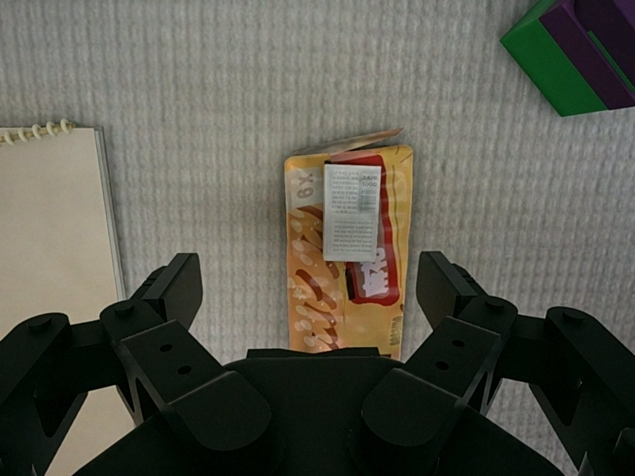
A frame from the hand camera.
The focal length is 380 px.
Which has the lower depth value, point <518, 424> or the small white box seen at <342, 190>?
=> the small white box seen at <342, 190>
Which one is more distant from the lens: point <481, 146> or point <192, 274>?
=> point <481, 146>
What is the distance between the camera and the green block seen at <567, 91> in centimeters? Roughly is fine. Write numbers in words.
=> twenty-one centimetres
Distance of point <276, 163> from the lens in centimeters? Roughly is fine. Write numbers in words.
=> twenty-four centimetres
